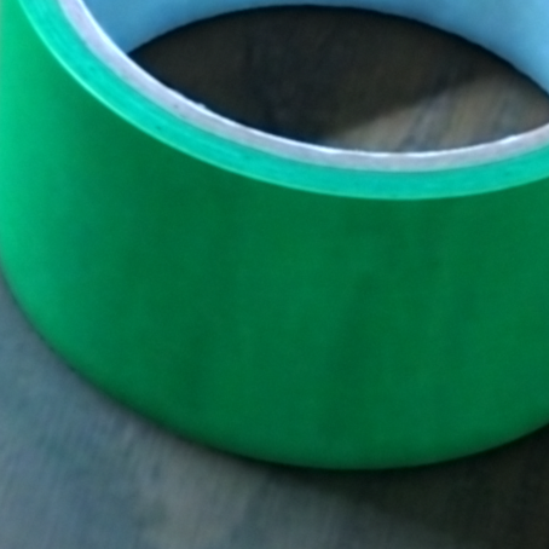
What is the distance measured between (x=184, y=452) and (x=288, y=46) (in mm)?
74

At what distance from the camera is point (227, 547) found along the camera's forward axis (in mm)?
465

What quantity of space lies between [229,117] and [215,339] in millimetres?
60

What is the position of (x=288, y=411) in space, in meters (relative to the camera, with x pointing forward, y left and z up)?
(0.467, -0.002, -0.017)

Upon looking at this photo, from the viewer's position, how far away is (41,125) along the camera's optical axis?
0.461m

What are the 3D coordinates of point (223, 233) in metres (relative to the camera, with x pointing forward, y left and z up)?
(0.448, 0.006, 0.005)

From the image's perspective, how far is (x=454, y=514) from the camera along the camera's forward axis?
0.472 metres

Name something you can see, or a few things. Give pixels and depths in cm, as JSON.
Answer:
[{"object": "green tape roll", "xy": [215, 289], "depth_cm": 45.5}]

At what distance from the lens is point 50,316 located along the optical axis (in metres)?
0.481

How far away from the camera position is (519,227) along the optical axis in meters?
0.448

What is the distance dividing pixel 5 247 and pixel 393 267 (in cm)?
6.3

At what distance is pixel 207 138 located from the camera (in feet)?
1.452

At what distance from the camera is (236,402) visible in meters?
0.468

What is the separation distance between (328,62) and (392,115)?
0.013m

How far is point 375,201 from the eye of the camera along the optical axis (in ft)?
1.440
